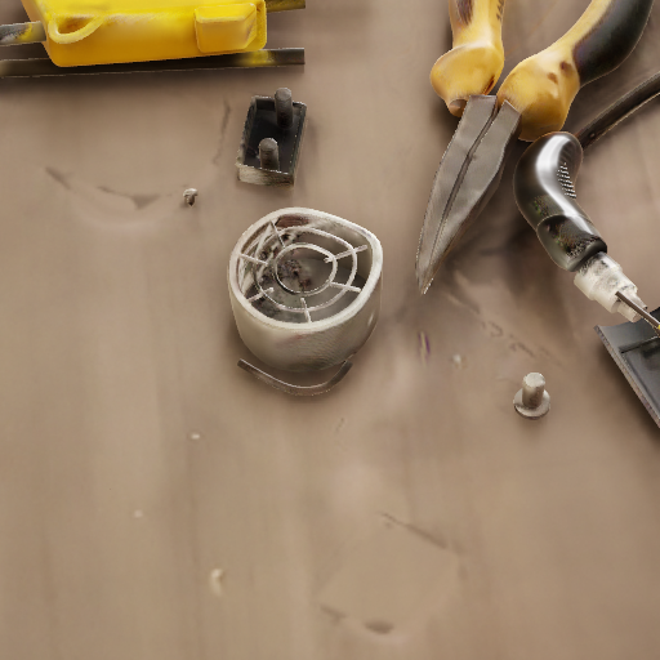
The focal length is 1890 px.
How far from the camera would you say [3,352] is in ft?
1.730

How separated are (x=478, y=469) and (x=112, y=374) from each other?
10.4cm

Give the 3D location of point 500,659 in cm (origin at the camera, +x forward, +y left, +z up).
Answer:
(47.0, -4.2, -8.2)

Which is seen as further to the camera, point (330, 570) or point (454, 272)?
point (454, 272)

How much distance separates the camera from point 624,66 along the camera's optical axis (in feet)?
1.918

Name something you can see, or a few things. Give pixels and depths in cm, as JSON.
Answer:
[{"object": "small silver metal pin", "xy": [539, 402], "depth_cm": 50.8}, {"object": "small black plastic component", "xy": [279, 159], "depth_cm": 56.3}, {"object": "round grille", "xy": [324, 259], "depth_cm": 54.1}]

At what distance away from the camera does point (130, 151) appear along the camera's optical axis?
0.569m

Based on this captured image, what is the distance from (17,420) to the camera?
514 mm

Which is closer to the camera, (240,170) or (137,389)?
(137,389)

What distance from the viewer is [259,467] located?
0.504m

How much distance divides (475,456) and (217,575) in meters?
0.076

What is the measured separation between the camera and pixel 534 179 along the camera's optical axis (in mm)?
523

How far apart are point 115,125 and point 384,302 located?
105mm

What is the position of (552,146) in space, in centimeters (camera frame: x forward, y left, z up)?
(54.3, -6.4, 5.3)

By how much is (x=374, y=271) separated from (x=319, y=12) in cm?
12.2

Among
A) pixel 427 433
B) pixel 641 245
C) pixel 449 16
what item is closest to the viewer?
pixel 427 433

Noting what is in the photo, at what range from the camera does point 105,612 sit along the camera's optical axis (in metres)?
0.480

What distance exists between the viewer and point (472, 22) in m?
0.572
